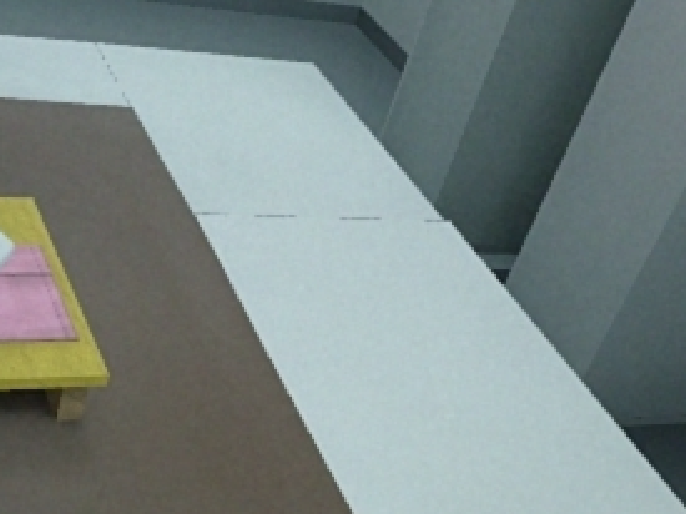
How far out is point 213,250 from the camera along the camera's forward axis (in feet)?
7.55

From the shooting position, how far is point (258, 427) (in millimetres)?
1901

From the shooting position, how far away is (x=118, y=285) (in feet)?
6.96

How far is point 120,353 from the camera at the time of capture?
6.422 feet

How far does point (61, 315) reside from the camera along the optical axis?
1.81 meters

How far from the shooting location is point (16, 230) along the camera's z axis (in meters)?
1.98

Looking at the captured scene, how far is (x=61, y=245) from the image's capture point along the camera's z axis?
217.4 cm

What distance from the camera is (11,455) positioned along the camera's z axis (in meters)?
1.68

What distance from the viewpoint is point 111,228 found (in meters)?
2.28
